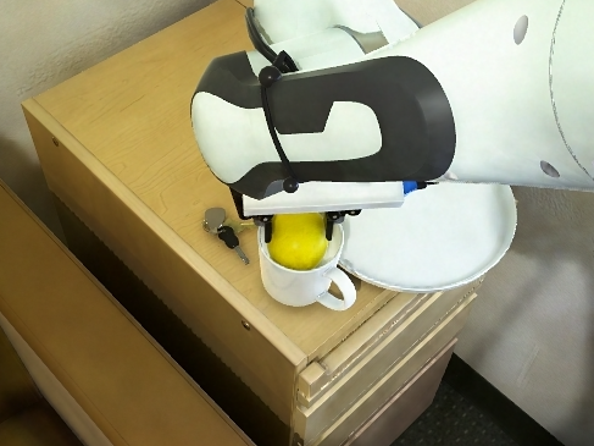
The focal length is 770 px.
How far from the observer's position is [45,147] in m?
1.089

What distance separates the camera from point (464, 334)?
147.7 cm

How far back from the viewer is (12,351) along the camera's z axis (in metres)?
1.045

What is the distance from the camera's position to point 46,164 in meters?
1.134

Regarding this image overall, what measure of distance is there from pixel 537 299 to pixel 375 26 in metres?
0.853

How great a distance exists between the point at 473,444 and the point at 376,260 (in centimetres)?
77.6

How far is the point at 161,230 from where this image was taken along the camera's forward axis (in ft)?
3.080

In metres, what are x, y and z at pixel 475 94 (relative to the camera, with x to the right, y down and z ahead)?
(0.077, -0.056, 0.335)

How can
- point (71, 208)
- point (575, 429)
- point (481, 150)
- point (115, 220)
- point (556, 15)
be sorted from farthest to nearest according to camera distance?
point (575, 429)
point (71, 208)
point (115, 220)
point (481, 150)
point (556, 15)

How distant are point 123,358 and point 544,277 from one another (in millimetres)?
683

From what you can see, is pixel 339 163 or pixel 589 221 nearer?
pixel 339 163

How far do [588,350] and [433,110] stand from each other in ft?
3.321

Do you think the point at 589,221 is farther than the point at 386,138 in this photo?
Yes

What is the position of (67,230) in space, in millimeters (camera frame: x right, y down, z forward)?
(-374, 12, 1264)

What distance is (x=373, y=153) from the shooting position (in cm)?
38.0

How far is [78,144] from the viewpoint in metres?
1.018

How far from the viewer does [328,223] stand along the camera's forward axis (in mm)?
794
